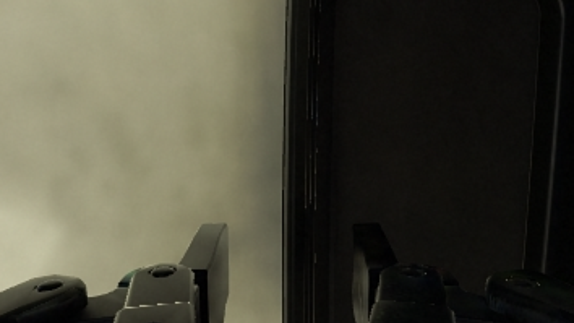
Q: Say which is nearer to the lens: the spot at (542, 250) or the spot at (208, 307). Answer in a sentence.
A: The nearer to the camera, of the spot at (542, 250) and the spot at (208, 307), is the spot at (208, 307).
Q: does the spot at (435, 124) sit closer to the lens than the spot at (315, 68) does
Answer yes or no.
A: no
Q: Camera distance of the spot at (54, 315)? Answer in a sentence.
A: The spot at (54, 315) lies at roughly 9.3cm from the camera.
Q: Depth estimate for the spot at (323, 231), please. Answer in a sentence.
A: The depth of the spot at (323, 231) is 21.0cm.
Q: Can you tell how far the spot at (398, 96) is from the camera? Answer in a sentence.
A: The distance between the camera and the spot at (398, 96) comes out to 20.8cm.
